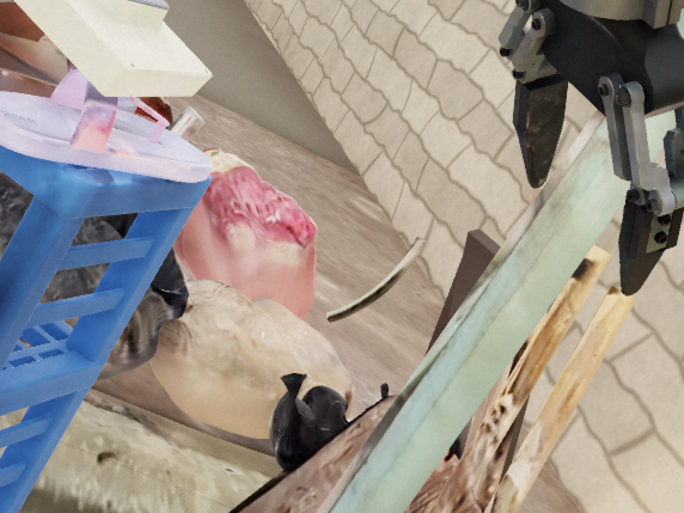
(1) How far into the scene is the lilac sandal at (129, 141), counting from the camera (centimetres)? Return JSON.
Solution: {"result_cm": 76.3}
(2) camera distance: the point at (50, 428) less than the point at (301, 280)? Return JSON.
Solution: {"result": true}
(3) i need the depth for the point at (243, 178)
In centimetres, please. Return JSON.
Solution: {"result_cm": 127.4}
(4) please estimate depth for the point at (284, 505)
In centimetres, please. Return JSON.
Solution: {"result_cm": 119.2}
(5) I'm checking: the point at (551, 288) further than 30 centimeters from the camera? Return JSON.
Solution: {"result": true}
